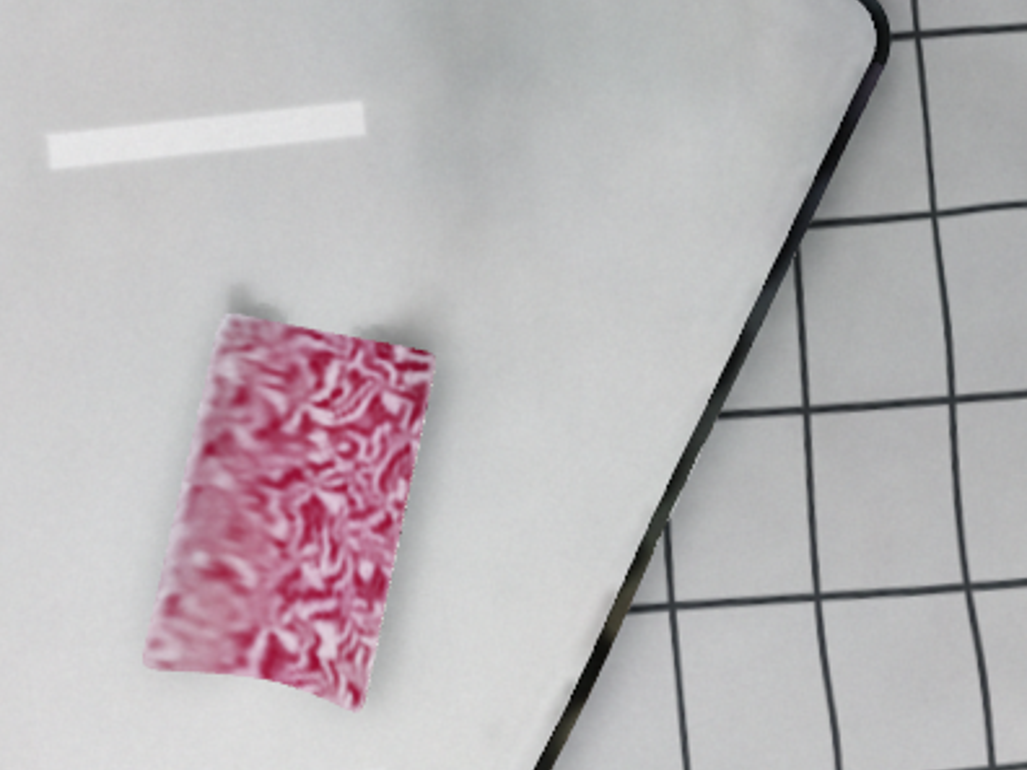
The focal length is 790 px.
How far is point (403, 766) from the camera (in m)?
0.194
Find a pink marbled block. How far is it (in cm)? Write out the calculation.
Location: (265, 525)
Edges: (254, 678), (327, 332)
Apparent size = sqrt((327 - 254)^2 + (678 - 332)^2) = 354 px
Real size ≈ 8.7 cm
Depth = focal length * real size / apparent size = 790 * 8.7 / 354 = 19.4 cm
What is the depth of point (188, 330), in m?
0.199
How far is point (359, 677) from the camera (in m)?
0.187
